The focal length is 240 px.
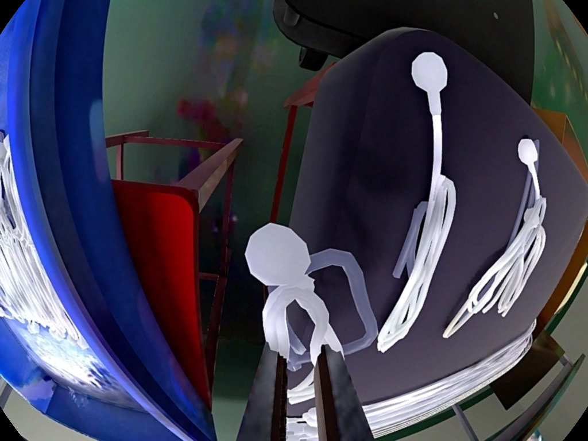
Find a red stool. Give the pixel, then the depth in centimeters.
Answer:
(157, 228), 14.8 centimeters

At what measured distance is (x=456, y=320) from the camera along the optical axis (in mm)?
131

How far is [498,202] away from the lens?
0.108m

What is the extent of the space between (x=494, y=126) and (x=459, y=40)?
0.272 m

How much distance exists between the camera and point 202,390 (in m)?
0.239

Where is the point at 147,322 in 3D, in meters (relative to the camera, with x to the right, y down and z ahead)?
(-0.121, 0.084, 0.159)

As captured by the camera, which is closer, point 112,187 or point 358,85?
point 358,85

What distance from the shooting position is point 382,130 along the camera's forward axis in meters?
0.086

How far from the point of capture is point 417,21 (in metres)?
0.201

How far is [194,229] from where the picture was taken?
0.155 meters

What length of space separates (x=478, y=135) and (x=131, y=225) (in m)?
0.220

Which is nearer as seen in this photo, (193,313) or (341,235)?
(341,235)

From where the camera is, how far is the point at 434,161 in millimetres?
85

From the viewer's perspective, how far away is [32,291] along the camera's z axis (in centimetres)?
13.3

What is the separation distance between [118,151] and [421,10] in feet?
2.046

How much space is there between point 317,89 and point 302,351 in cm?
15.9

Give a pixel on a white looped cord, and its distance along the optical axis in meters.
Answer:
(276, 256), 0.054 meters

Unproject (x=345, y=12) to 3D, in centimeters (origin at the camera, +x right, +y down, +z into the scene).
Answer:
(5.8, -23.5, 19.5)
